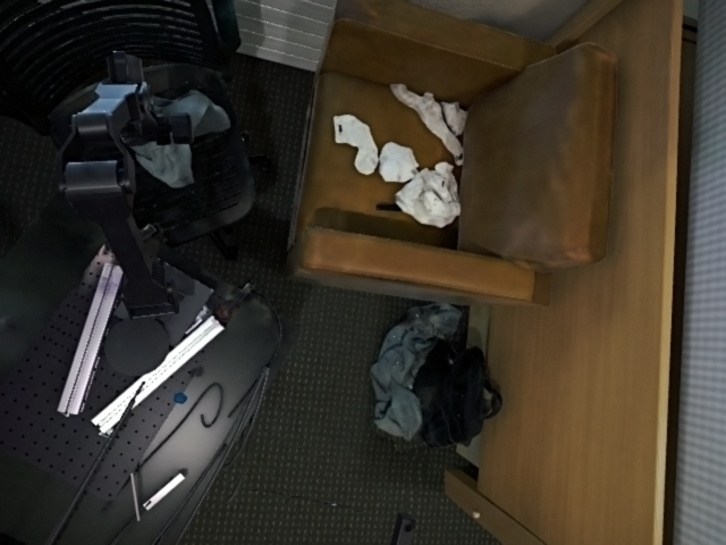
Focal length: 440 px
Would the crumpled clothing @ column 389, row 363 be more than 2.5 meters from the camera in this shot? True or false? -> False
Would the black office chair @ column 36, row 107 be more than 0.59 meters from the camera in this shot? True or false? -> True
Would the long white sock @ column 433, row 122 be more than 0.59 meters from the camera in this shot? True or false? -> True
